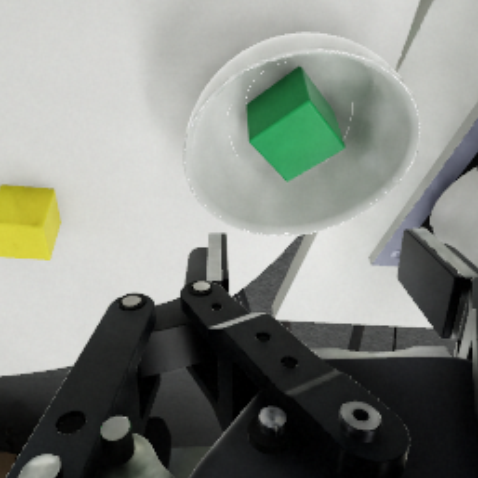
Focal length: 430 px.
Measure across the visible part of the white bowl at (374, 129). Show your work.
Real span ≈ 15.0 cm
Edge pixels: (202, 207), (390, 66)
Span in the image = √((390 - 202)² + (207 - 66)²) = 235 px
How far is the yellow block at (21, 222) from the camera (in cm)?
40.0
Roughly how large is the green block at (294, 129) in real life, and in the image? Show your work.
Real span ≈ 6.6 cm
Edge pixels: (266, 91), (318, 163)
Span in the image = √((318 - 266)² + (163 - 91)²) = 89 px
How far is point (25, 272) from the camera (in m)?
0.505
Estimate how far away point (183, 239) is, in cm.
46.5
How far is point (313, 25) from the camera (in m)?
0.294
